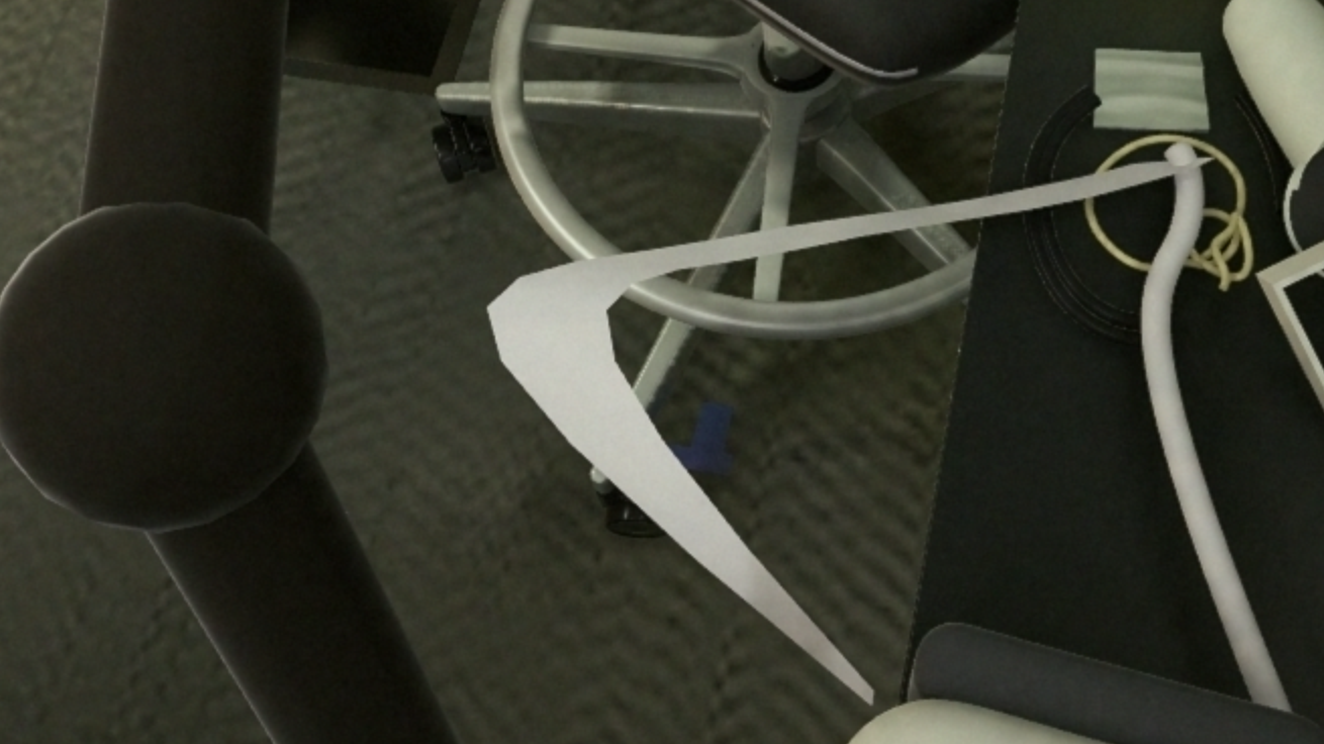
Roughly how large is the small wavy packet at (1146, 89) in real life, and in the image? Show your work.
Physical span: about 3.9 cm
Opposite edges: (1093, 88), (1204, 92)
Span in pixels = sqrt((1204 - 1093)^2 + (92 - 88)^2) = 111 px
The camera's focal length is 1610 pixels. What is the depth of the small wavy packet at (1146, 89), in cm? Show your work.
Depth = focal length * physical span / span in pixels = 1610 * 3.9 / 111 = 56.6 cm
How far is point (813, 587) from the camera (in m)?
1.35
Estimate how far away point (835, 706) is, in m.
1.30
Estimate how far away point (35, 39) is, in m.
1.74
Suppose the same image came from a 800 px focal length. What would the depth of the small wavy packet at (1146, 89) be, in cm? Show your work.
Depth = focal length * physical span / span in pixels = 800 * 3.9 / 111 = 28.1 cm
